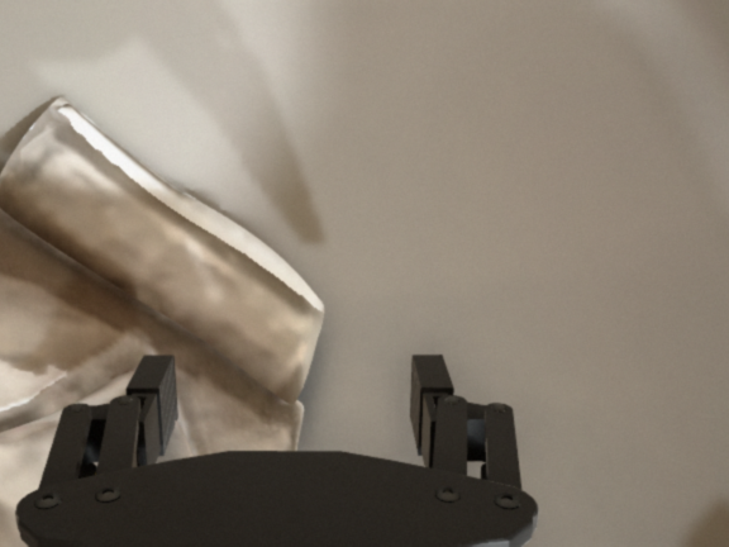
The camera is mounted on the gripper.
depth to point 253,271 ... 10 inches
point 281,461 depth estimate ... 6 inches
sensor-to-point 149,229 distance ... 10 inches
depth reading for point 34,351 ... 9 inches
